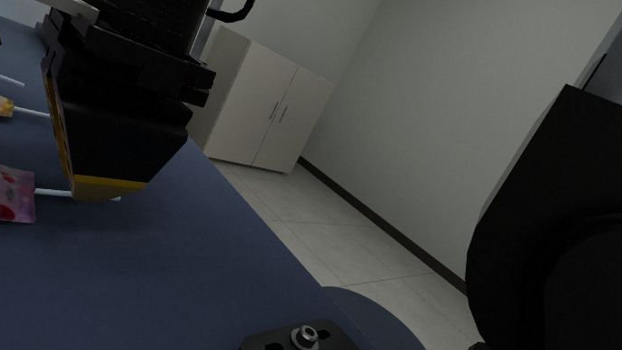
From where the picture was taken, the spot at pixel (24, 249) is about 17.3 centimetres away.
A string stretched from the spot at pixel (330, 259) to the spot at pixel (304, 254) would measure 18.0 centimetres.
The camera is separated from the spot at pixel (304, 254) by 205.1 centimetres.
The spot at pixel (126, 53) lies at roughly 15.2 centimetres from the camera.
The spot at pixel (270, 318) sits 21.3 centimetres from the camera.
